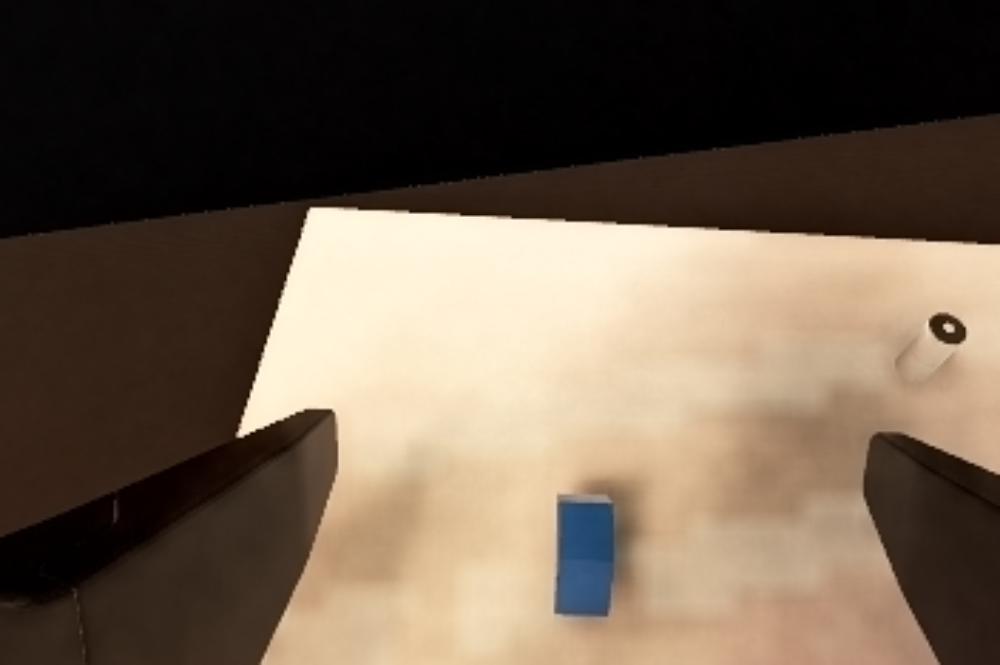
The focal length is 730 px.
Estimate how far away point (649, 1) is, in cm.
61.3
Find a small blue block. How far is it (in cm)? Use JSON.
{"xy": [592, 575], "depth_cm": 12.3}
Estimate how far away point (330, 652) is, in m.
0.14
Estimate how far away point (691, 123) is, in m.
0.74
